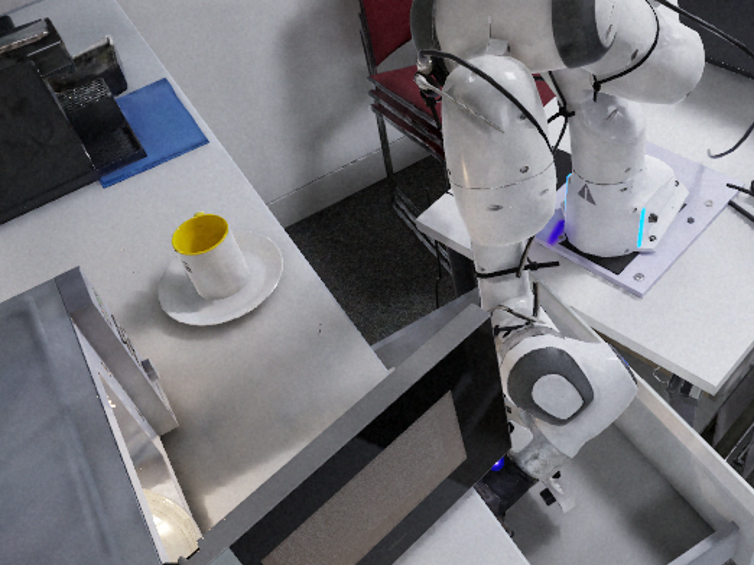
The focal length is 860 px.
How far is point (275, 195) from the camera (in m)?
2.616
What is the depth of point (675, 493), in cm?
117.5
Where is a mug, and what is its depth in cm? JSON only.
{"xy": [218, 257], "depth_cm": 119.5}
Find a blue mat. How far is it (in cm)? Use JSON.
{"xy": [155, 106], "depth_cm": 159.5}
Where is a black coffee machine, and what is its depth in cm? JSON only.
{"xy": [16, 127], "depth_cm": 135.1}
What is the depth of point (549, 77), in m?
1.192
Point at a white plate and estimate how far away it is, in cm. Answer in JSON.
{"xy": [257, 246], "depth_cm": 130.1}
